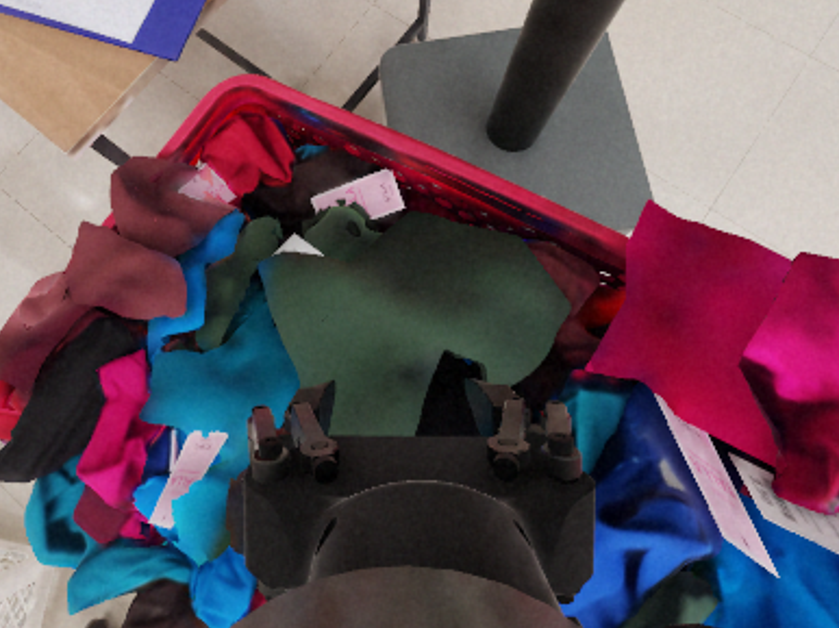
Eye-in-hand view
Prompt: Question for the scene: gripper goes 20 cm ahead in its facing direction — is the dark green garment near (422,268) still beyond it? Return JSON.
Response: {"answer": false}

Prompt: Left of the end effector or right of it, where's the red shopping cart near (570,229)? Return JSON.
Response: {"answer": "right"}

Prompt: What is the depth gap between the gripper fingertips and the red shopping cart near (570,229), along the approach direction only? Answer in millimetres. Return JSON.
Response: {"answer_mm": 169}

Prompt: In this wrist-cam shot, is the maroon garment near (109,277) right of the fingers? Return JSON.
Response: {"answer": false}

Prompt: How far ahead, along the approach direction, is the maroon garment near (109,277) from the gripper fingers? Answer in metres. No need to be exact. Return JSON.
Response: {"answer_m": 0.17}

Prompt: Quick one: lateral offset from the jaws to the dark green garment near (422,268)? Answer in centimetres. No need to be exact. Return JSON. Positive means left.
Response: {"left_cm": -2}

